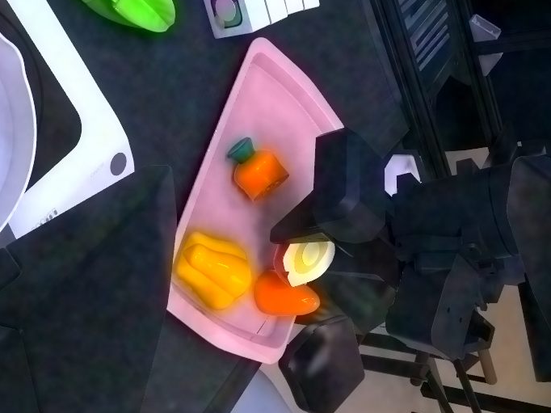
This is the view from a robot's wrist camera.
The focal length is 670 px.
(1) Am I right that the orange toy food at (267, 171) is wider than 72 millimeters? True or false?
Solution: False
(2) Am I right that the bell pepper at (225, 272) is wider than 100 millimeters? True or false?
Solution: False
(3) What's the camera's distance to the bell pepper at (225, 272)? Answer in a sentence.
Solution: It's roughly 456 millimeters from the lens.
(4) Say the depth of the orange toy food at (267, 171). Answer in a sentence.
Solution: I'd say 476 millimeters.
